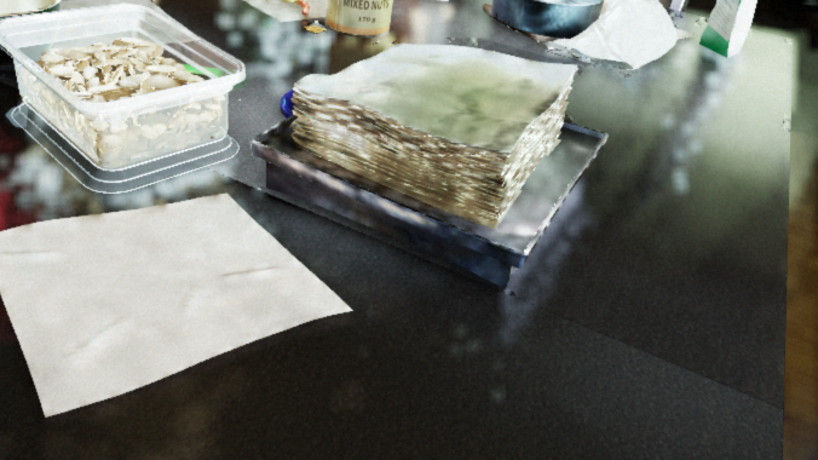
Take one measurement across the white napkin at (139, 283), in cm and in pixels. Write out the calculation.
True span: about 16.2 cm
Edge pixels: (14, 329), (270, 236)
Span in the image = sqrt((270 - 14)^2 + (329 - 236)^2) = 272 px
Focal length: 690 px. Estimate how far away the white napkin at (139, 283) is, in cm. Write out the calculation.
Distance = focal length * true span / span in the image = 690 * 16.2 / 272 = 41.1 cm
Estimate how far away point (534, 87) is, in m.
0.55
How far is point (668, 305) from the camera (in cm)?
47.1
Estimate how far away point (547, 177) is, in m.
0.53
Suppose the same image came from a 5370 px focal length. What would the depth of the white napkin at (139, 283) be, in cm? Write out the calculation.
Distance = focal length * true span / span in the image = 5370 * 16.2 / 272 = 319.8 cm
